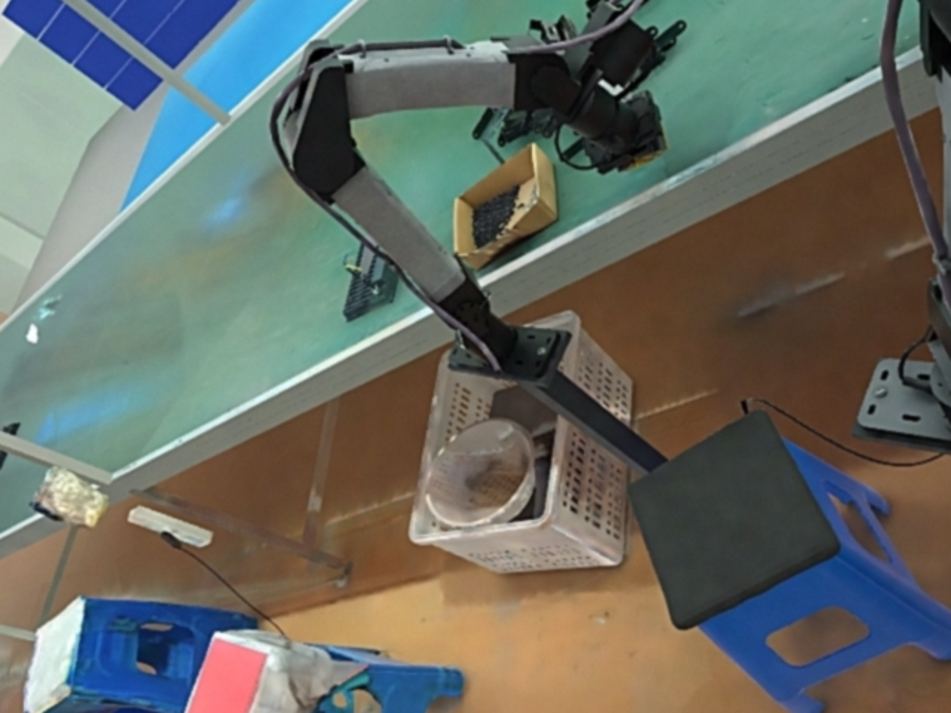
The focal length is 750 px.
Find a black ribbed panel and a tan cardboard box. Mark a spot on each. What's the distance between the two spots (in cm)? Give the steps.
Black ribbed panel: at (375, 293), depth ≈ 133.6 cm
Tan cardboard box: at (500, 181), depth ≈ 121.5 cm
Gap across the image ≈ 27.2 cm
Depth gap = 133.6 - 121.5 = 12.1 cm
Distance = √(gap across the image² + depth gap²) = √(27.2² + 12.1²) = 29.8 cm
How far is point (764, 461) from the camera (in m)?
1.03
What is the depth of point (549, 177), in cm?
115.0
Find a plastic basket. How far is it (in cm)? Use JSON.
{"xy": [554, 535], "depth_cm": 158.9}
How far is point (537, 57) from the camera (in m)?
0.79
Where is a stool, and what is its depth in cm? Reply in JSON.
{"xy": [262, 684], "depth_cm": 152.2}
